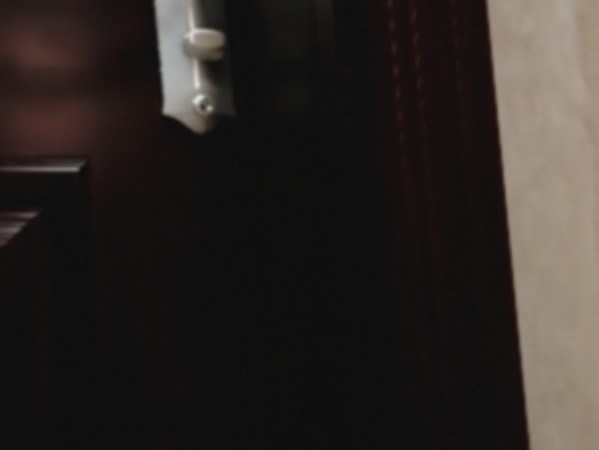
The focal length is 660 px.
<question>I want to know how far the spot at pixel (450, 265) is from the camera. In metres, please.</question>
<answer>0.313 m</answer>
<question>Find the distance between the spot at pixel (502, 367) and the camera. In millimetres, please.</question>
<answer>315 mm</answer>
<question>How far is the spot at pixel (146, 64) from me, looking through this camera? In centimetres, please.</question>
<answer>40.4 cm</answer>
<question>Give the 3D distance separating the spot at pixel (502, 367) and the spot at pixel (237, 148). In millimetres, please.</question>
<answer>206 mm</answer>
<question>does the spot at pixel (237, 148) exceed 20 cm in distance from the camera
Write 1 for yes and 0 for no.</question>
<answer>1</answer>
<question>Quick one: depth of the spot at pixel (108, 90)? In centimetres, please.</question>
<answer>39.2 cm</answer>
